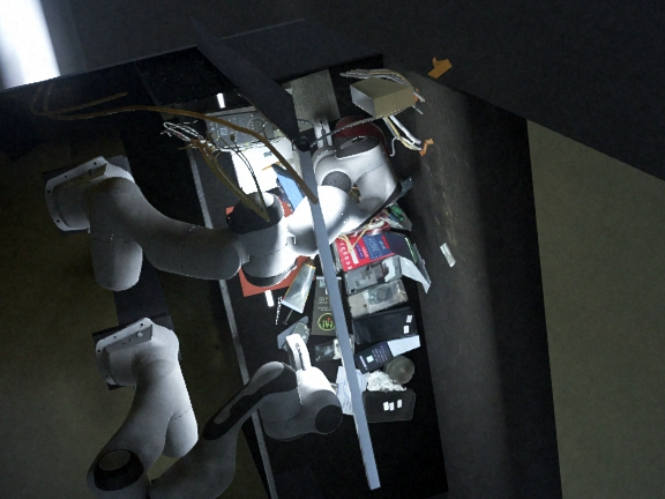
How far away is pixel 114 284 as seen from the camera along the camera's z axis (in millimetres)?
2028

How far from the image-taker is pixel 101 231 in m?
1.985

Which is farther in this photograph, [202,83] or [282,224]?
[202,83]

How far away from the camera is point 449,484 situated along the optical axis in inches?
116.96

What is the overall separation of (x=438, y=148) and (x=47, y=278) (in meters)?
1.587

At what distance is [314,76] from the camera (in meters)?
2.409

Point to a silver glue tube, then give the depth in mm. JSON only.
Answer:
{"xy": [300, 289], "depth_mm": 2581}

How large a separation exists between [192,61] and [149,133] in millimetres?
285

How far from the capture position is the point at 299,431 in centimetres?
207.6

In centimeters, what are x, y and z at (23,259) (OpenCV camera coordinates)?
(-104.6, 3.3, 312.2)

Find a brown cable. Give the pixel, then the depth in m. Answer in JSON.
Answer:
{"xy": [274, 149], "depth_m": 1.843}

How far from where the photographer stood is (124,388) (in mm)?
3392

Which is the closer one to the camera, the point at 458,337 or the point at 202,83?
the point at 458,337

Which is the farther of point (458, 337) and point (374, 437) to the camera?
point (374, 437)

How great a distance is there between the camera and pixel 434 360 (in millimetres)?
2750

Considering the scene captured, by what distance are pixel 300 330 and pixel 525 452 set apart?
737 millimetres

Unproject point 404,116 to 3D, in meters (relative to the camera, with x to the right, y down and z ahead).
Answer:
(0.185, -0.342, 2.399)

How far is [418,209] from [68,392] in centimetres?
157.3

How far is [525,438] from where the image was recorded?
218.7cm
